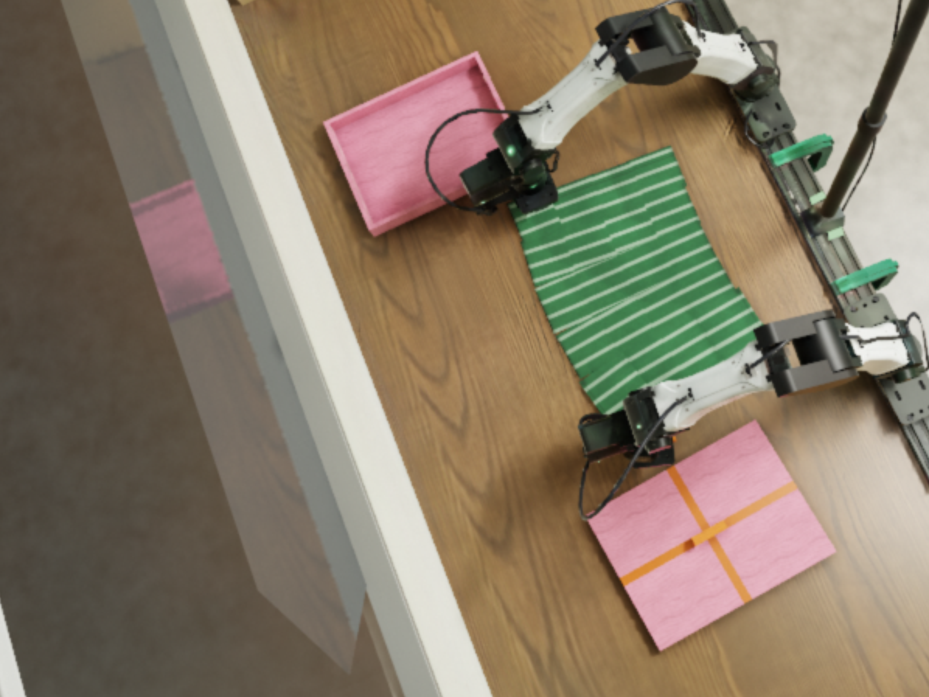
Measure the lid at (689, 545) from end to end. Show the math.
Actual size ≈ 30.5 cm
Edge pixels: (622, 583), (795, 486)
Apparent size = √((795 - 622)² + (583 - 486)²) = 198 px
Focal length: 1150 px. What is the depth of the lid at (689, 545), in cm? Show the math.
Depth = focal length · actual size / apparent size = 1150 · 30.5 / 198 = 177.1 cm
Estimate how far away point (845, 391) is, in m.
1.809
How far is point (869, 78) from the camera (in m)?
2.690
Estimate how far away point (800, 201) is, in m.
1.871
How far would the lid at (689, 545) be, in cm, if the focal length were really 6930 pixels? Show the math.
Depth = focal length · actual size / apparent size = 6930 · 30.5 / 198 = 1067.5 cm
